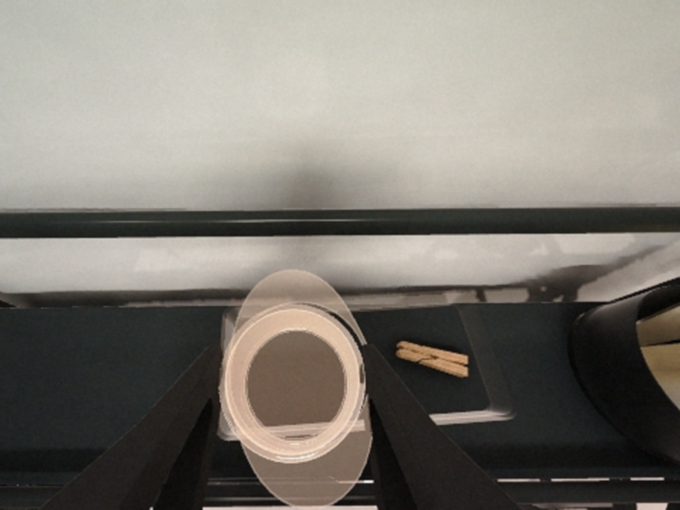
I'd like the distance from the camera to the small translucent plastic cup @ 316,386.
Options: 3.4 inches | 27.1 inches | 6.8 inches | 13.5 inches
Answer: 3.4 inches
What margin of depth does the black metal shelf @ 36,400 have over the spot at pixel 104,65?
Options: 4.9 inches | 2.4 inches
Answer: 2.4 inches
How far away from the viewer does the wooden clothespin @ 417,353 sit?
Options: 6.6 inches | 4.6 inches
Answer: 6.6 inches
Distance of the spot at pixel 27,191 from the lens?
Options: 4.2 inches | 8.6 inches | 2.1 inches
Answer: 4.2 inches
